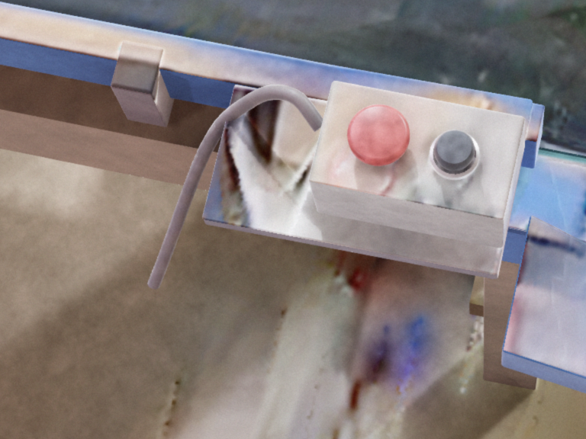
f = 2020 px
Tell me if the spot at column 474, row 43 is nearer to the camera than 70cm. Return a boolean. false
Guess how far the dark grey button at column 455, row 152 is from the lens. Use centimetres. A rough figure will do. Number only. 124
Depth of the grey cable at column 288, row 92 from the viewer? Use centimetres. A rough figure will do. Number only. 131
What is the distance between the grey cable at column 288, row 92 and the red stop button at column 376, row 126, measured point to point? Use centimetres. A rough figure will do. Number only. 8
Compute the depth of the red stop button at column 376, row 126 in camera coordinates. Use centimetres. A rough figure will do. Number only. 125
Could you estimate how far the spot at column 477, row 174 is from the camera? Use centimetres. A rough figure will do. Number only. 126
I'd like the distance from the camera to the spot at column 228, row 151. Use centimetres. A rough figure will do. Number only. 135
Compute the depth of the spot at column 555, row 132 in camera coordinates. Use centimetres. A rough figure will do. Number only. 140
